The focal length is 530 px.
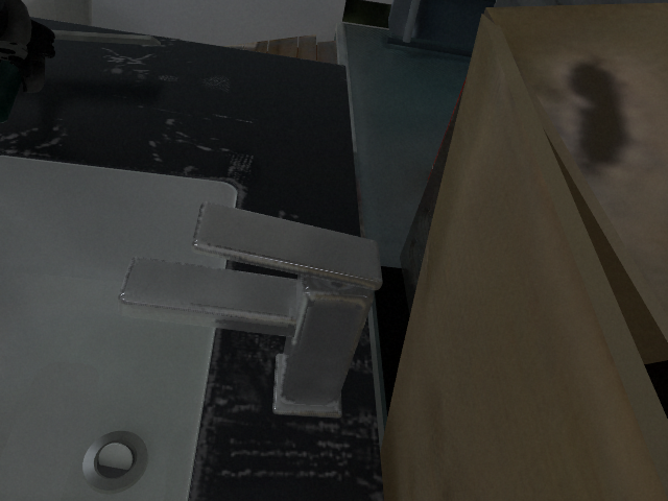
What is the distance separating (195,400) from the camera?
521 mm

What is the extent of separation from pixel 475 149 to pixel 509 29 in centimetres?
4.2

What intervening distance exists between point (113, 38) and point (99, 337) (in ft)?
1.109

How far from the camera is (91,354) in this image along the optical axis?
0.551 m

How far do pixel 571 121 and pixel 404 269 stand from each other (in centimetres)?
108.6

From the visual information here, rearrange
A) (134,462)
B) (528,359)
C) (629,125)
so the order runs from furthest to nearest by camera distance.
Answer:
(134,462) > (629,125) > (528,359)

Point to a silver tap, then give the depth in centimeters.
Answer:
[294,313], 30.4 centimeters

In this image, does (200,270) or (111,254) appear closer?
(200,270)

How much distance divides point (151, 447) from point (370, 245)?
32.8 centimetres

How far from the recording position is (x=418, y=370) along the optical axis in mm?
276

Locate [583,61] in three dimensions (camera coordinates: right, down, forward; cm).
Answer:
(8.4, -6.4, 18.0)

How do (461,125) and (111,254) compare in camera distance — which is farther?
(111,254)

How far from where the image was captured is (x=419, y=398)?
0.269 m

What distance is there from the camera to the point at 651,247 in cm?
14.8

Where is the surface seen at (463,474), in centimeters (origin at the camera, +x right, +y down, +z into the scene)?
(4.4, 7.6, 18.1)

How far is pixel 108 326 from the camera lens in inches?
22.65

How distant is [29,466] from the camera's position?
467 millimetres

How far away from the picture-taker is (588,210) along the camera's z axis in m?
0.257
